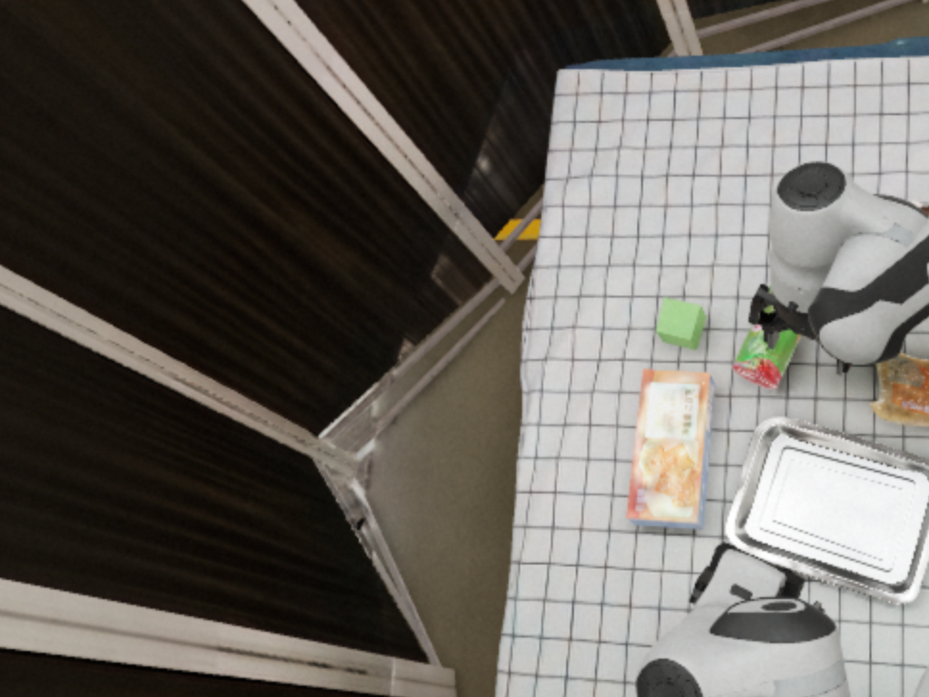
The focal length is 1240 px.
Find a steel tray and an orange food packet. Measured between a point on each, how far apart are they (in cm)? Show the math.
Steel tray: pixel (891, 500), depth ≈ 157.9 cm
Orange food packet: pixel (928, 402), depth ≈ 159.0 cm
Gap in the image plane ≈ 13.3 cm
Depth gap = 159.0 − 157.9 = 1.1 cm
Straight-line distance = √(gap in the image plane² + depth gap²) = √(13.3² + 1.1²) = 13.3 cm
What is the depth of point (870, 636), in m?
1.530
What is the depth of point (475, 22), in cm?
202.1
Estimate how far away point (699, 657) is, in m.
1.066
